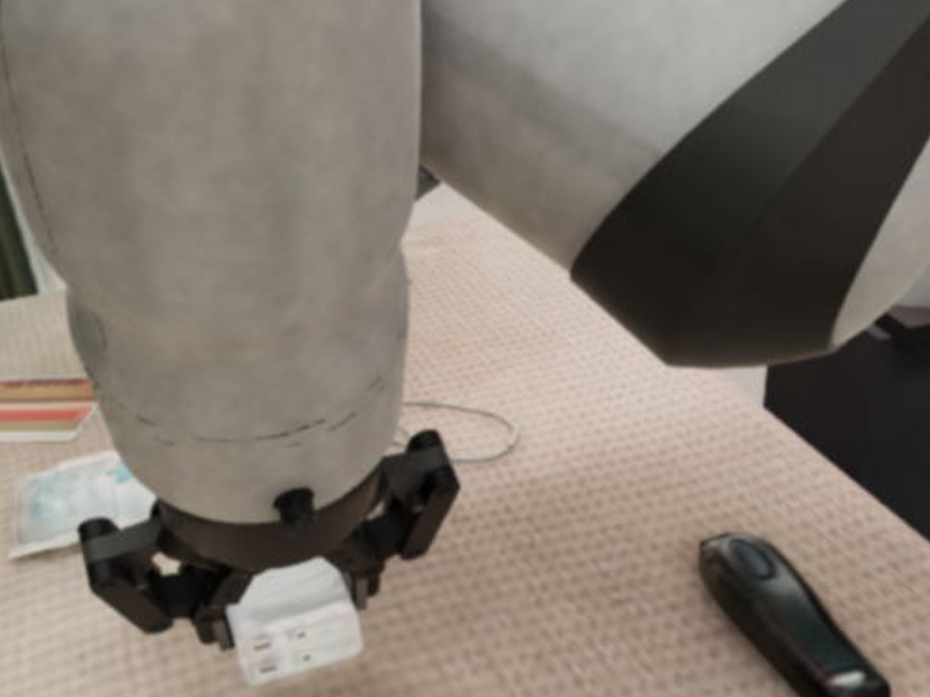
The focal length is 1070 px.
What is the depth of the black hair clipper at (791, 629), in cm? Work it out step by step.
Actual size ≈ 3.6 cm
Opposite edges: (761, 656), (823, 602)
Size in pixels = √((823 − 761)² + (656 − 602)²) = 82 px
Distance = focal length × actual size / size in pixels = 1070 × 3.6 / 82 = 47.0 cm
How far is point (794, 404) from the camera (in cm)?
85.9
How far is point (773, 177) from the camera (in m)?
0.197
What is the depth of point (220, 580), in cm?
38.4
